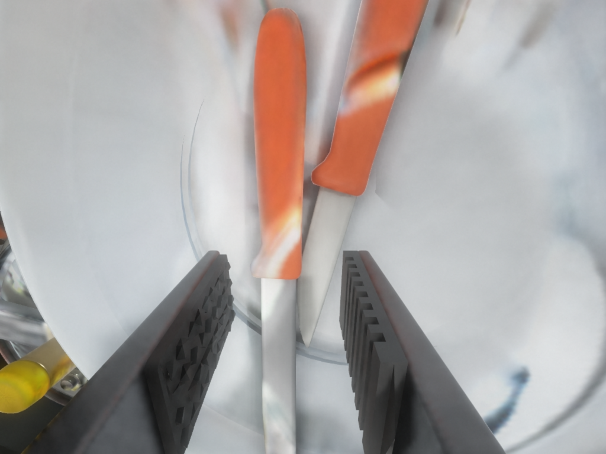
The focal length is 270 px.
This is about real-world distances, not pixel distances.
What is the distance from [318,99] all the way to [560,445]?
0.15 m

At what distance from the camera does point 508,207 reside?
100mm

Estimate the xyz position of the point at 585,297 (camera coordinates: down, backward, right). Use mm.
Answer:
(26, -97, 104)

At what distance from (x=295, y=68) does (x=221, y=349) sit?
0.08 m

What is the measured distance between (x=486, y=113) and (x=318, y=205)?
0.07 meters

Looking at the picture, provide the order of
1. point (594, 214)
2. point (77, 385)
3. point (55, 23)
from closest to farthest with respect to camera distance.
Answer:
point (55, 23) → point (594, 214) → point (77, 385)

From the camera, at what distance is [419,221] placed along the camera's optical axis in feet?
0.34

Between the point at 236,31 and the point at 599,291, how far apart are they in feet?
0.52

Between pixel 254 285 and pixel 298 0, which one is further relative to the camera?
pixel 254 285

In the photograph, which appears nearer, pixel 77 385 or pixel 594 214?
pixel 594 214

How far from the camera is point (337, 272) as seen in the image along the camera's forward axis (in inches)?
4.34

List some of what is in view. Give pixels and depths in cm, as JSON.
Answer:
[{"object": "orange knife", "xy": [290, 94], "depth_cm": 8.3}, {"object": "orange cutlery handle", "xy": [372, 90], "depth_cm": 8.1}]

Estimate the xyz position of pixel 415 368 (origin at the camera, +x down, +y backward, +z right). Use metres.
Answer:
(0.020, -0.038, 0.016)

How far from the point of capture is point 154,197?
0.322 ft

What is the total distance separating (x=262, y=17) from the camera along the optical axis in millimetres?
89

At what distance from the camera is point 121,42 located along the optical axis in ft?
0.26

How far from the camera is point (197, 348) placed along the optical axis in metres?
0.05

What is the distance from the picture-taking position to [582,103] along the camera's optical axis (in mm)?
89
